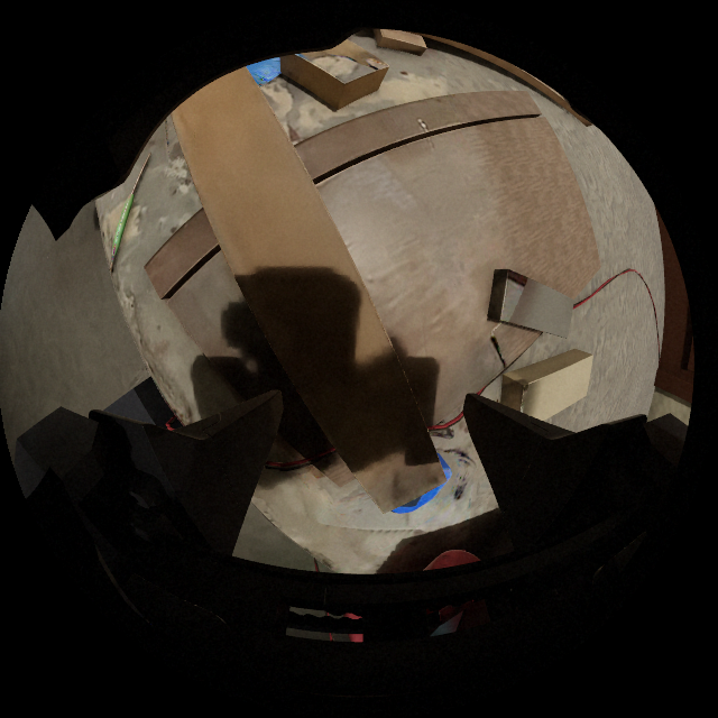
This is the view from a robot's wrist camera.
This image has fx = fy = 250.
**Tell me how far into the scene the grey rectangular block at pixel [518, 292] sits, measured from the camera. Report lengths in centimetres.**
It's 16.9 centimetres away.

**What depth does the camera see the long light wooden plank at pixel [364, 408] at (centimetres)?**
The depth is 13.5 centimetres.

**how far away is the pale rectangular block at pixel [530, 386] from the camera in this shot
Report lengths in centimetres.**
I'd estimate 20.4 centimetres.

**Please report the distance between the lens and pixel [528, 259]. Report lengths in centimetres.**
Maybe 18.3 centimetres.

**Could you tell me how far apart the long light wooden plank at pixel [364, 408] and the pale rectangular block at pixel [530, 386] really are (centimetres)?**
Estimated: 17.9 centimetres.

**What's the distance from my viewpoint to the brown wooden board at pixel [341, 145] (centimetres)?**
Around 12.9 centimetres.

